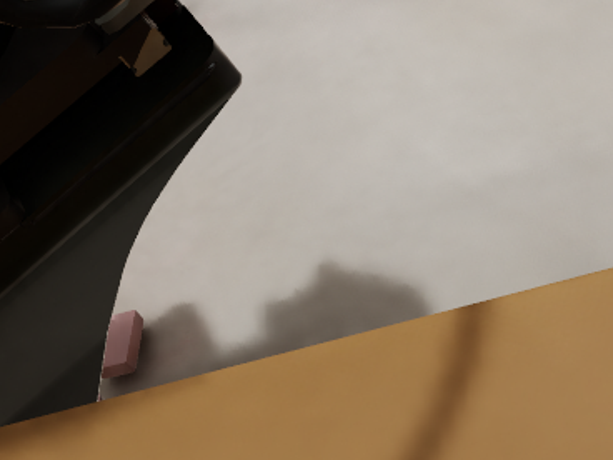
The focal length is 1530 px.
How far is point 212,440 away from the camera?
0.908ft

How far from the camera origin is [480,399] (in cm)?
26.0

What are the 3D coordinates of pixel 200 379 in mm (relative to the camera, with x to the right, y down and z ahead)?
(-20, 28, 290)

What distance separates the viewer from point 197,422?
0.924 ft

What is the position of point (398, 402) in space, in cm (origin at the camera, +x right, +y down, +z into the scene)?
(1.6, 3.0, 26.6)

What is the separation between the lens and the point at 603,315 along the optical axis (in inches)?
10.35

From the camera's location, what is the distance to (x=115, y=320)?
0.421 m

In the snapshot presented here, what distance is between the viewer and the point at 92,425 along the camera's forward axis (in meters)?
0.292

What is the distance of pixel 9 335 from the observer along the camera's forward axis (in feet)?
1.074

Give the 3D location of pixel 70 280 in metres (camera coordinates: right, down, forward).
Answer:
(-0.051, 0.011, 0.326)

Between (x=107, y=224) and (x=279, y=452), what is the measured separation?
0.074 metres

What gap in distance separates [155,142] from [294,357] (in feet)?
0.182

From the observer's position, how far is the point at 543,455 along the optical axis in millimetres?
246

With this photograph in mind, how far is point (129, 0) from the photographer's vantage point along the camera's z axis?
29.3 cm

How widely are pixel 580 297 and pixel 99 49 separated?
10.3cm

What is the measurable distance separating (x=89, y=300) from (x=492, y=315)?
0.339ft
